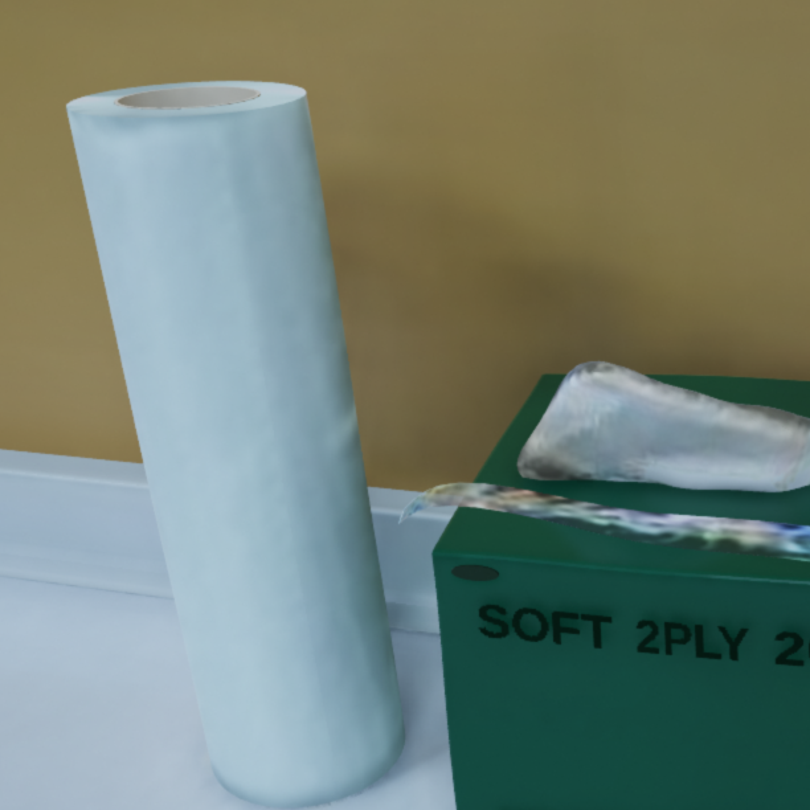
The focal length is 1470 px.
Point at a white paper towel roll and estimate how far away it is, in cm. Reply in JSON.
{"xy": [230, 293], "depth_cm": 38.9}
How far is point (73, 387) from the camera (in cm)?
58.1
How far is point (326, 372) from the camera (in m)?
0.414
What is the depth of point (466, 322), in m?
0.516
